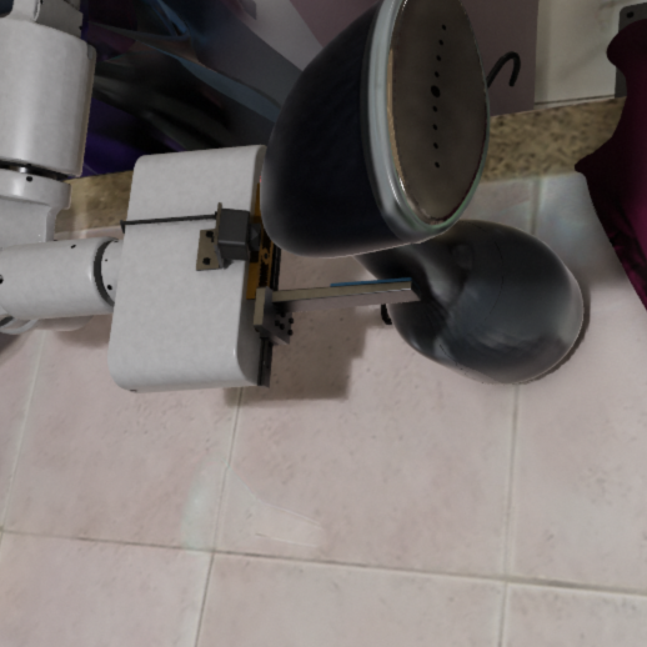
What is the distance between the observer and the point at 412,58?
1.157ft

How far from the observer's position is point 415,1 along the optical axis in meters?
0.361

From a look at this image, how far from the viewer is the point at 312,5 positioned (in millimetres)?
1104

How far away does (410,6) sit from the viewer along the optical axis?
359 millimetres

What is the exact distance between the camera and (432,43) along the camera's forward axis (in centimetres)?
36.2

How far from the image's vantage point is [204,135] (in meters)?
1.118

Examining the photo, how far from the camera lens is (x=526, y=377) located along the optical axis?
0.573 m

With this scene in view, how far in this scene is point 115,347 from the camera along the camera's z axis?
1.786ft
